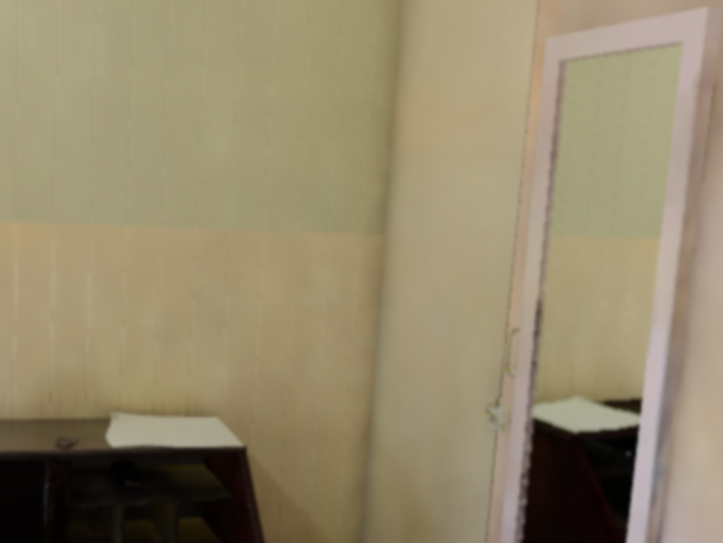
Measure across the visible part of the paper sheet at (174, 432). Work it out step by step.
True size ≈ 28.3 cm
Edge pixels: (109, 428), (236, 436)
Apparent size = √((236 - 109)² + (436 - 428)²) = 127 px
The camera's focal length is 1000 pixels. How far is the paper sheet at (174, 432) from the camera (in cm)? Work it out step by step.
Distance = focal length × true size / apparent size = 1000 × 28.3 / 127 = 222.8 cm
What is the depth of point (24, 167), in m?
2.209
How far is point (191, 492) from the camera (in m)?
2.193
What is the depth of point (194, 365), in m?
2.400
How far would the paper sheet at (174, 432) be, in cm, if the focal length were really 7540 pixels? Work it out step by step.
Distance = focal length × true size / apparent size = 7540 × 28.3 / 127 = 1680.2 cm
